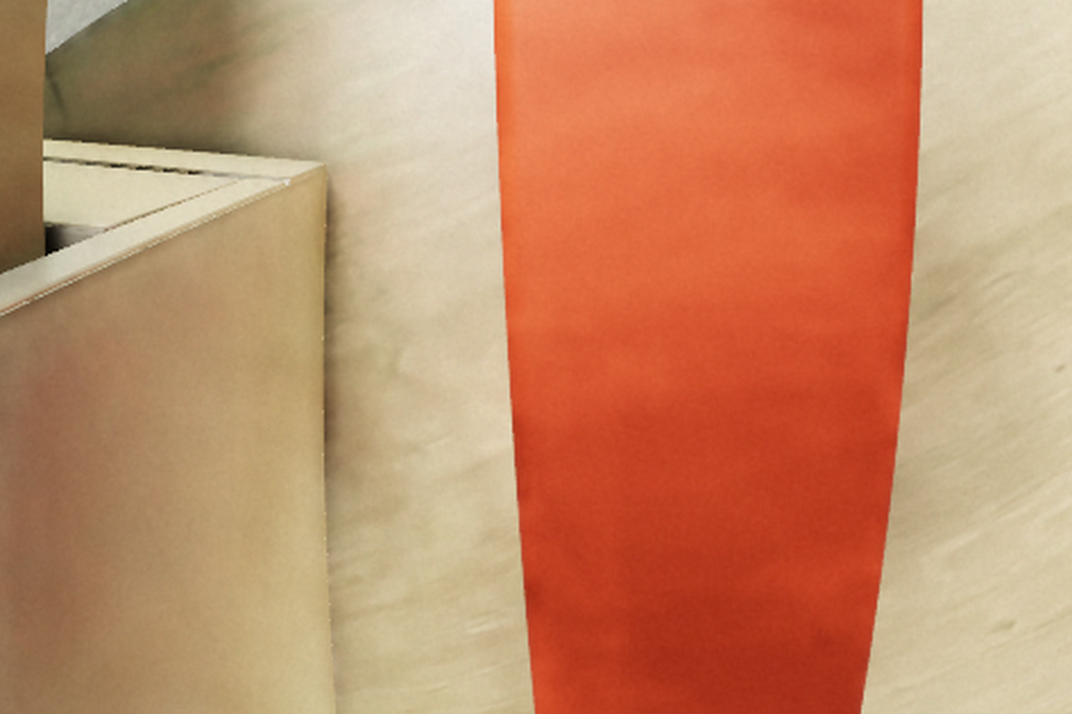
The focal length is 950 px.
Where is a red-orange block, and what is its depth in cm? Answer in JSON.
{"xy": [669, 703], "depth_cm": 11.7}
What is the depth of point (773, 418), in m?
0.11
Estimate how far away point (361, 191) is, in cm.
32.2
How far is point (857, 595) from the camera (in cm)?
11.2
